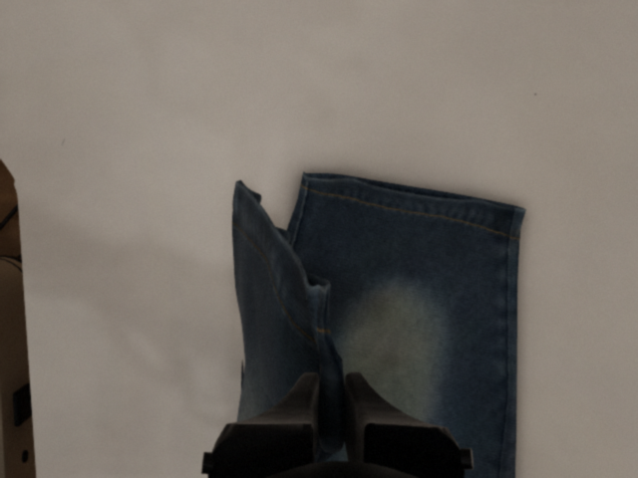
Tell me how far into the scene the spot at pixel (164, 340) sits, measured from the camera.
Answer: 0.415 m.
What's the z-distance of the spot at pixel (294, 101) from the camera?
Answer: 0.424 m.
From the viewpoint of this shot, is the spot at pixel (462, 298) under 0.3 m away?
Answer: Nope.
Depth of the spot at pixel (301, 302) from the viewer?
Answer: 0.215 m.
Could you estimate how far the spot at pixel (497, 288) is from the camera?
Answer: 0.433 m.
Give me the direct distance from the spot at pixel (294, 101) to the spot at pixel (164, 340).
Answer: 0.211 m.
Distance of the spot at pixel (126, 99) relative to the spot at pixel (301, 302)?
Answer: 0.271 m.
